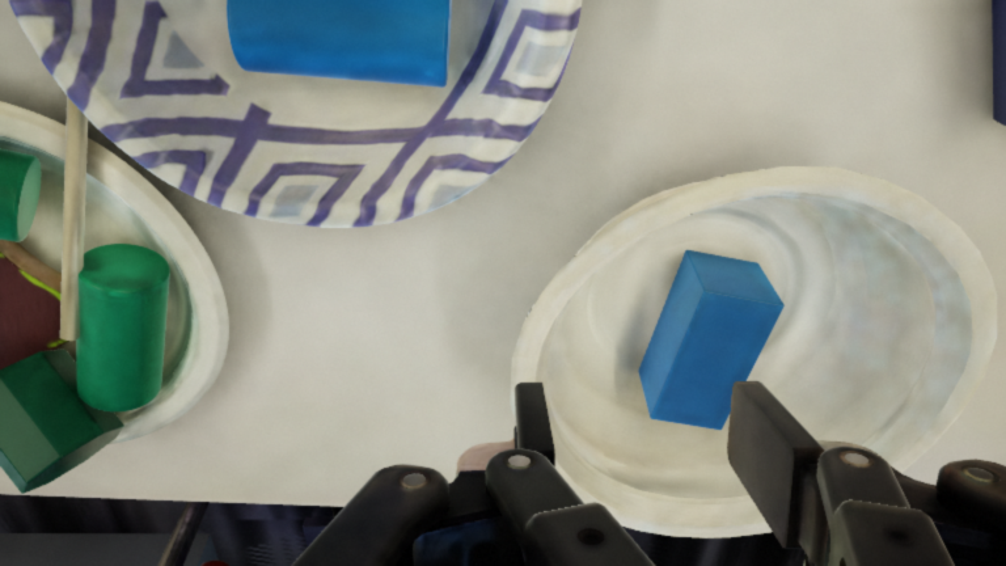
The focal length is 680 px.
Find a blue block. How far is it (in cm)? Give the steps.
Location: (718, 349)
Edge pixels: (677, 422), (742, 259)
Size in the image = √((742 - 677)² + (422 - 259)²) = 175 px
Actual size ≈ 6.7 cm
Distance from the camera = focal length × actual size / size in the image = 680 × 6.7 / 175 = 26.0 cm
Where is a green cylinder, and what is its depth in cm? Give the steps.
Location: (126, 324)
Edge pixels: (119, 411), (125, 243)
Size in the image = √((125 - 119)² + (411 - 243)²) = 168 px
Actual size ≈ 6.5 cm
Distance from the camera = focal length × actual size / size in the image = 680 × 6.5 / 168 = 26.3 cm
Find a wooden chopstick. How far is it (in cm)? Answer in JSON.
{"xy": [79, 159], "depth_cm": 21.5}
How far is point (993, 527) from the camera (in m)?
0.111
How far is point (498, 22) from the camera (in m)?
0.200
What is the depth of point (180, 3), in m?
0.207
